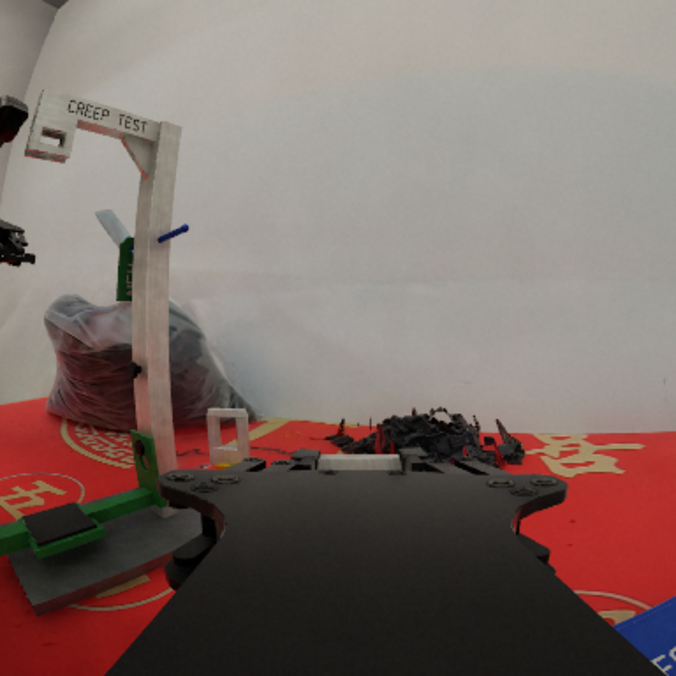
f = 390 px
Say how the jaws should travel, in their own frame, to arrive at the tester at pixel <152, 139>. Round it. The gripper should go 18 centimetres left, 23 centimetres up and 11 centimetres forward.
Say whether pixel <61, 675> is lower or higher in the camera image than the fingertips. Pixel <61, 675> is lower in the camera image.
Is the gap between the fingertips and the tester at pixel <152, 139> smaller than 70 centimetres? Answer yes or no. Yes
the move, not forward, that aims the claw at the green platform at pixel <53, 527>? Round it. Slide 22 centimetres left and 8 centimetres down.
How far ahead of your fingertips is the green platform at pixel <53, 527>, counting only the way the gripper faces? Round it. 7 centimetres ahead.
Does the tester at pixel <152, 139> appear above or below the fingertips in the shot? In the shot, the tester at pixel <152, 139> is above the fingertips.
